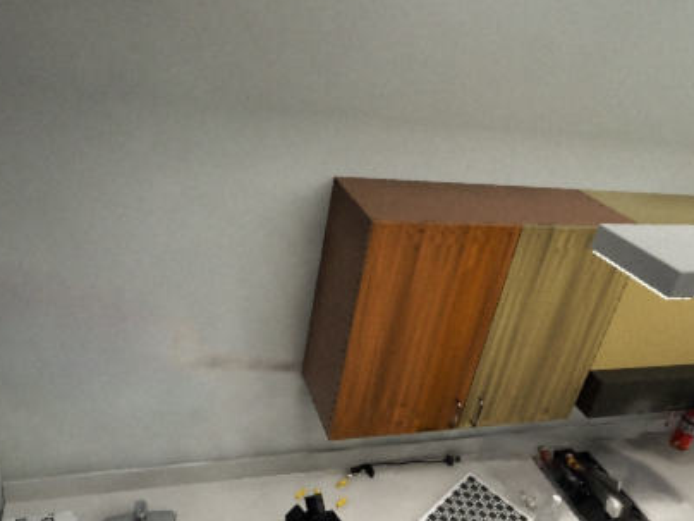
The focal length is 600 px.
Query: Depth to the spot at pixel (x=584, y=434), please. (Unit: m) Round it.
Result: It's about 2.9m away.
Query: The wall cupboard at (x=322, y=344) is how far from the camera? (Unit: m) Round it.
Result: About 2.0m.
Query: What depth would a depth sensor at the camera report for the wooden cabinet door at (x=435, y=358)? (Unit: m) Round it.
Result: I'd estimate 1.9m.
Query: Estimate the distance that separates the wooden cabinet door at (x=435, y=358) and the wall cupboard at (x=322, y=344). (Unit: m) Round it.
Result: 0.4m or so.
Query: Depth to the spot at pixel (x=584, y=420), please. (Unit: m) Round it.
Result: Looks like 2.9m.
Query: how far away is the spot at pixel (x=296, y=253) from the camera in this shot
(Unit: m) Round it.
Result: Roughly 2.0m from the viewpoint.
